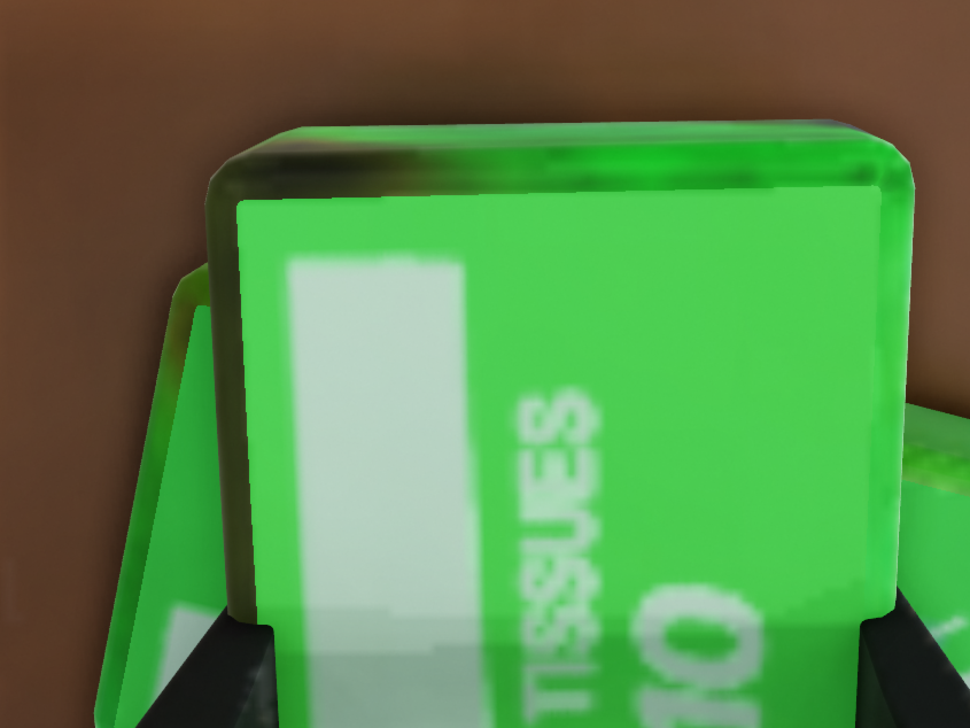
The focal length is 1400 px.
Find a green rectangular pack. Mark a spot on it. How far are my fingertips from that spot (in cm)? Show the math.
Where the fingertips would meet: at (570, 606), depth ≈ 11.2 cm
Green rectangular pack: at (471, 376), depth ≈ 9.4 cm
Ahead = object depth - fingertip depth = 9.4 - 11.2 = -1.8 cm
Right of the fingertips ≈ -0.6 cm
Down from the fingertips ≈ -1.9 cm
Straight-line distance = √(ahead² + right² + down²) = √((-1.8)² + (-0.6)² + (-1.9)²) = 2.7 cm
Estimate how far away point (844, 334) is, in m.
0.09
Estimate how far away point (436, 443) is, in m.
0.10
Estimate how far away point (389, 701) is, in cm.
10.0
